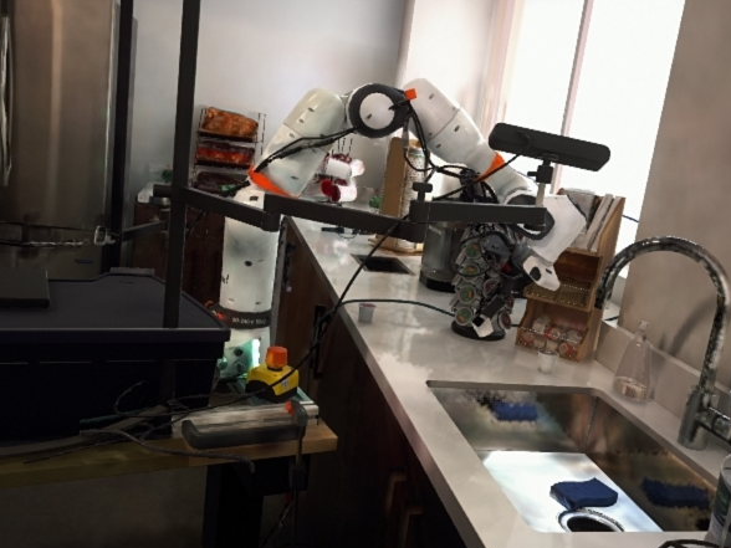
> Tell me how far into the scene the faucet near 699,435 sits, measured from the camera.
a) 2.64m b) 1.28m c) 0.62m d) 0.30m
b
> What distance separates the surface at 361,251 from the camera?
a) 1.92m b) 2.82m
b
> Please determine whether the surface at 715,429 is closer to the camera than the clear container near 637,368.
a) Yes b) No
a
> Quick check: how far is the faucet near 699,435 from the clear container near 637,368?
a) 0.86m b) 0.45m c) 0.24m d) 1.63m
c
> Is the distance from the camera to the surface at 454,205 greater than the distance to the surface at 384,283?
a) No b) Yes
a
> The surface at 715,429 and the surface at 427,124: distance?
a) 0.78m b) 0.45m
a
> depth from camera for the surface at 427,124
a) 1.42m b) 0.74m
a
